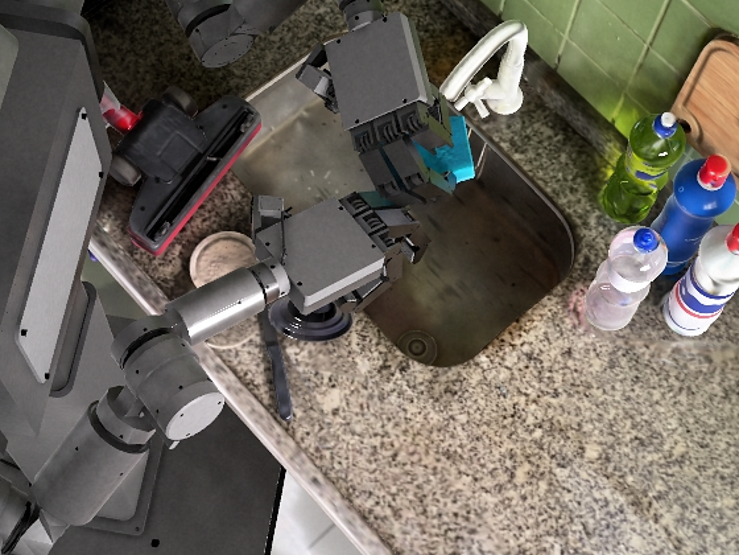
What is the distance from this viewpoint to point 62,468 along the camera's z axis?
52.58 inches

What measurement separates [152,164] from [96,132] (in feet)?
1.085

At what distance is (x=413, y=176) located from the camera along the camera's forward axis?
4.731ft

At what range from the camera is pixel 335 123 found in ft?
6.310

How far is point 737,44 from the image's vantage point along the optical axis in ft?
4.656

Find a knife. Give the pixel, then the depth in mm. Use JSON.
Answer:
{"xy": [280, 382], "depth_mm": 1604}

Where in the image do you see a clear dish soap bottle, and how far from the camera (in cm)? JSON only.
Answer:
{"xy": [614, 283], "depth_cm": 154.6}

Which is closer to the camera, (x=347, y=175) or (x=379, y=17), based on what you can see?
(x=379, y=17)

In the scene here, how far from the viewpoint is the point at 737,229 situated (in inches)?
56.94

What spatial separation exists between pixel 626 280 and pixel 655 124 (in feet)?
0.592

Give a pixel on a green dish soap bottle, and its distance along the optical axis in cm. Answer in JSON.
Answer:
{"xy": [640, 176], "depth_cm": 160.3}

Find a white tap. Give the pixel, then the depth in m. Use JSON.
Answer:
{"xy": [506, 87], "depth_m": 1.727}

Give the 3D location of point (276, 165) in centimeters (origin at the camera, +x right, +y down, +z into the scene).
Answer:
(-13.0, -15.6, 189.3)

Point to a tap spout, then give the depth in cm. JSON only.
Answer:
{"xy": [514, 35], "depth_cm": 158.9}

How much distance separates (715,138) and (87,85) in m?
0.708

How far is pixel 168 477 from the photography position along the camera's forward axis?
6.923 feet

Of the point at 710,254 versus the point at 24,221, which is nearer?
the point at 24,221

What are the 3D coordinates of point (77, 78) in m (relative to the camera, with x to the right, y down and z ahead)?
(-0.266, -0.181, 1.235)

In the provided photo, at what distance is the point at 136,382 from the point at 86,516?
0.170 meters

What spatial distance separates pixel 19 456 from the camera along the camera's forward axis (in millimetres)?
1788

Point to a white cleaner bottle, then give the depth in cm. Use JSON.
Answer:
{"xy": [715, 284], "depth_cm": 151.6}

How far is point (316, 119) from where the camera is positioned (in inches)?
75.73
